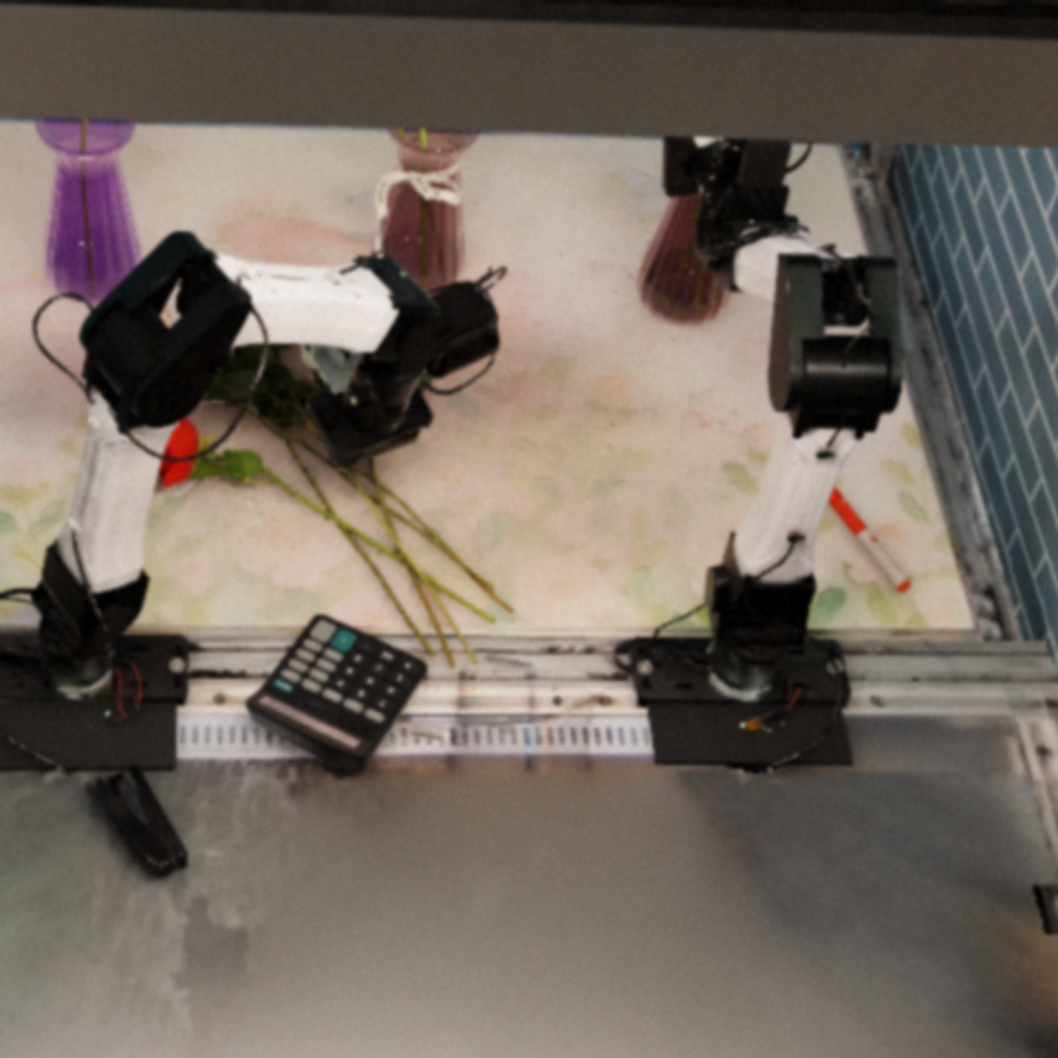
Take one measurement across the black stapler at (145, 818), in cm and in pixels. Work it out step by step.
Actual span ≈ 4.6 cm
Edge pixels: (114, 836), (162, 809)
Apparent span = √((162 − 114)² + (836 − 809)²) = 55 px
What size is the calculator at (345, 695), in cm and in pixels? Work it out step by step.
Actual span ≈ 12.1 cm
Edge pixels: (284, 656), (391, 725)
Apparent span = √((391 − 284)² + (725 − 656)²) = 127 px
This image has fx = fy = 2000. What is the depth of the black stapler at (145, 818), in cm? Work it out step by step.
Distance from the camera = focal length × actual span / apparent span = 2000 × 4.6 / 55 = 167.3 cm
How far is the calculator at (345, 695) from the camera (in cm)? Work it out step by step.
Distance from the camera = focal length × actual span / apparent span = 2000 × 12.1 / 127 = 190.6 cm
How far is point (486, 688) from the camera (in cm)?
184.3
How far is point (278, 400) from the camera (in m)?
2.02
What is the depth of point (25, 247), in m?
2.16
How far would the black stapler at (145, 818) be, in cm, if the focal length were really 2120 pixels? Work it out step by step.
Distance from the camera = focal length × actual span / apparent span = 2120 × 4.6 / 55 = 177.3 cm
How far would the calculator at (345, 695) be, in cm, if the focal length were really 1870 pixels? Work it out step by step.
Distance from the camera = focal length × actual span / apparent span = 1870 × 12.1 / 127 = 178.2 cm
